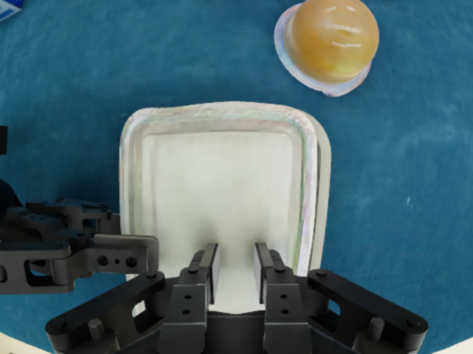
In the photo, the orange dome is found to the right of the gripper.
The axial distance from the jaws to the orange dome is 14 millimetres.
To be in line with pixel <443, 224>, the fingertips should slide 223 millimetres to the right.
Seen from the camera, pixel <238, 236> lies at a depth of 155 millimetres.
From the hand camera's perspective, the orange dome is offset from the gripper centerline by 142 millimetres up.
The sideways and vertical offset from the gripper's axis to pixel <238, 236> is 1 millimetre to the right and 14 millimetres up.
